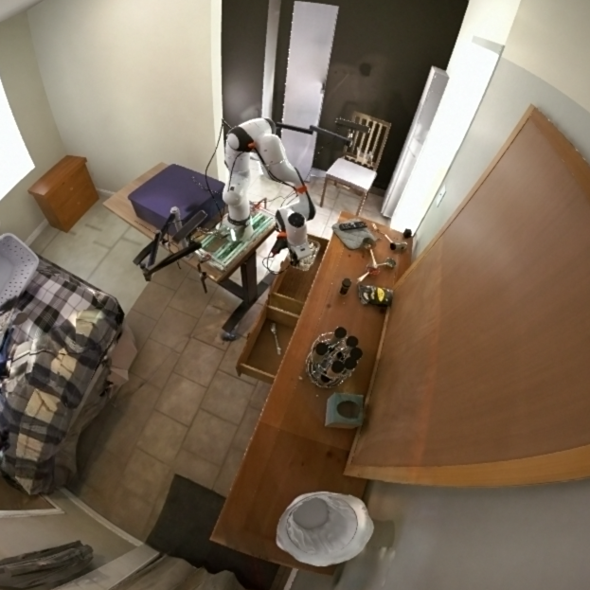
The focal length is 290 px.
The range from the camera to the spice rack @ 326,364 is 47.2 in.
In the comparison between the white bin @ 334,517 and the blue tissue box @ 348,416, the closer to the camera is the white bin.
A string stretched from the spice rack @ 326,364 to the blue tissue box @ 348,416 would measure 9.4 in.
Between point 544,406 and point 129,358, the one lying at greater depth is point 129,358.
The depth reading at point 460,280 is 30.0 in.
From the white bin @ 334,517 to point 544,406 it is 31.8 in.
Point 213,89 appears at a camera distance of 62.8 in.
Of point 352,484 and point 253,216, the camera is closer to point 352,484.
